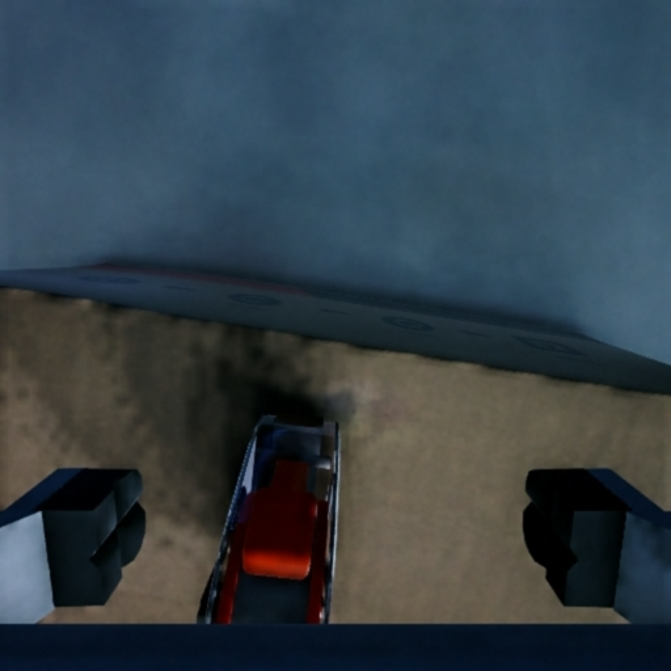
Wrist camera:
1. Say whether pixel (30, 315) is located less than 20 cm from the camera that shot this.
Yes
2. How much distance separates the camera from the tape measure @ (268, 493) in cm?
10.4
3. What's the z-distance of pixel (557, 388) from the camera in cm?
13.5
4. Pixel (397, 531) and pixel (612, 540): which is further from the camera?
pixel (397, 531)
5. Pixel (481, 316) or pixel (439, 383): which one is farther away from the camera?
pixel (481, 316)
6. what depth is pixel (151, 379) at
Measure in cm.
13.5
